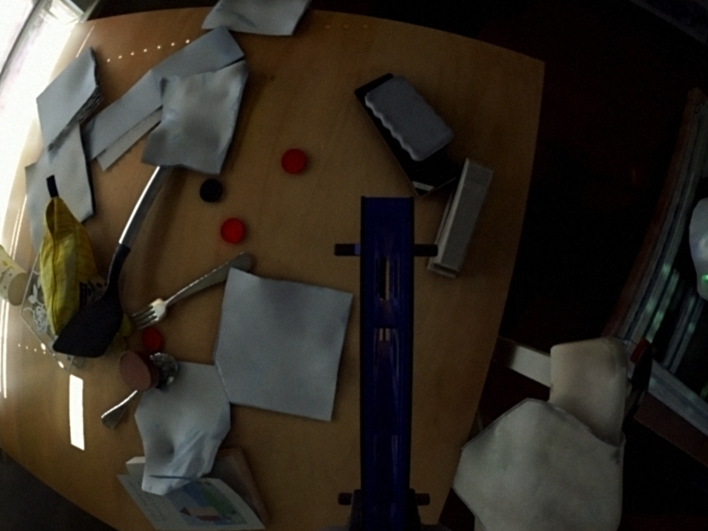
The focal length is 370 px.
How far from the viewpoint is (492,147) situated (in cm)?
44.2

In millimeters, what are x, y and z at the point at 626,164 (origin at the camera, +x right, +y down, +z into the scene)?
(1028, -407, 1132)

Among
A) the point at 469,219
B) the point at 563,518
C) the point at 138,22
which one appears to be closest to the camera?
the point at 563,518

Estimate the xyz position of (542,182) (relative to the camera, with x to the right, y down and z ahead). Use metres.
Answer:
(0.643, -0.295, 1.157)

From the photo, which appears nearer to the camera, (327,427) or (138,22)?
(327,427)

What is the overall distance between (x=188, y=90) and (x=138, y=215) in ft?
0.626

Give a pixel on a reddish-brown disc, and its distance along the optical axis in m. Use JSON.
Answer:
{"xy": [139, 368], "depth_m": 0.430}

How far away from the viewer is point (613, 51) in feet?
3.781

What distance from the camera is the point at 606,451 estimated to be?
0.239 meters

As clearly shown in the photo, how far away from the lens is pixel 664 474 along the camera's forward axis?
3.194ft

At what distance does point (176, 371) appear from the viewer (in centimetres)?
45.8

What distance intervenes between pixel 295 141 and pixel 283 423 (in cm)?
36.2

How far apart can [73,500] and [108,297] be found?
453 mm

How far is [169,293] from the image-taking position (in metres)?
0.467

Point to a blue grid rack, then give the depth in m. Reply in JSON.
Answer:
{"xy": [376, 425], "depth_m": 0.120}

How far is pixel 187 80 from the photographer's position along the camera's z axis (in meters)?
0.469

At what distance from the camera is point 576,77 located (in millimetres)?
1162

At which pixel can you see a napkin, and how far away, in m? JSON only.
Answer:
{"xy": [274, 344], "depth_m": 0.446}

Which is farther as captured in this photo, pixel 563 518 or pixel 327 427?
pixel 327 427

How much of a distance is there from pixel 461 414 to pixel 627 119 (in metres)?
1.419

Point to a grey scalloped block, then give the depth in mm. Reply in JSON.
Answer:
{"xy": [398, 104], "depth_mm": 407}
